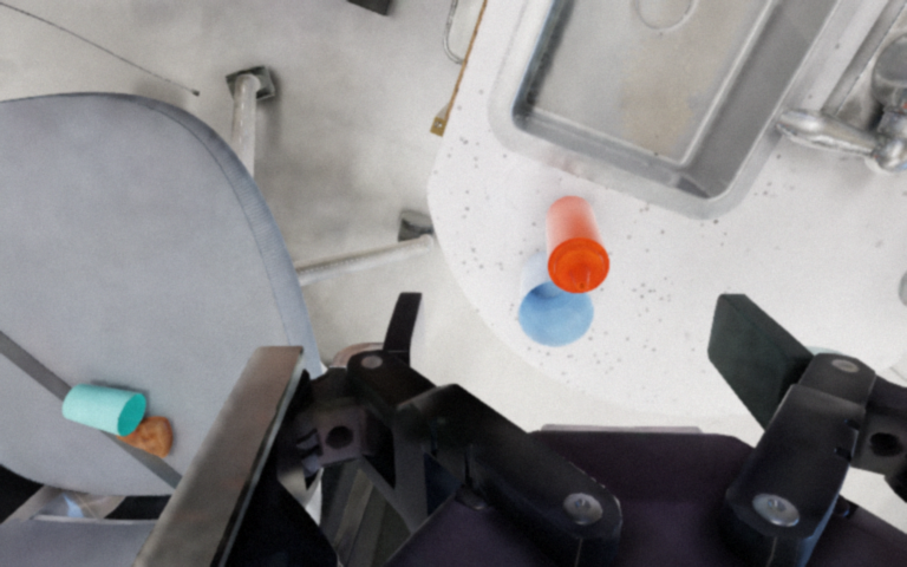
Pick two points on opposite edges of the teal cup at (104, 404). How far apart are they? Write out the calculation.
Actual span ≈ 4.5 cm
Edge pixels: (97, 428), (110, 387)
Span in pixels = √((110 - 97)² + (428 - 387)²) = 43 px
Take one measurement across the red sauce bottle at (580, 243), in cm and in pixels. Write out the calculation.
Actual span ≈ 3.4 cm
Edge pixels: (547, 245), (603, 243)
Span in pixels = √((603 - 547)² + (245 - 243)²) = 56 px
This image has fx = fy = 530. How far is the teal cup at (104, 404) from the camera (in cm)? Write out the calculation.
Distance = focal length · actual span / span in pixels = 530 · 4.5 / 43 = 55.5 cm
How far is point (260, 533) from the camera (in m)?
0.076
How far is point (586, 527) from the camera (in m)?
0.068
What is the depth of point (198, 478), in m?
0.077
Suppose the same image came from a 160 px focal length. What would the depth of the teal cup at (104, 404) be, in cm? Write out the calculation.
Distance = focal length · actual span / span in pixels = 160 · 4.5 / 43 = 16.7 cm
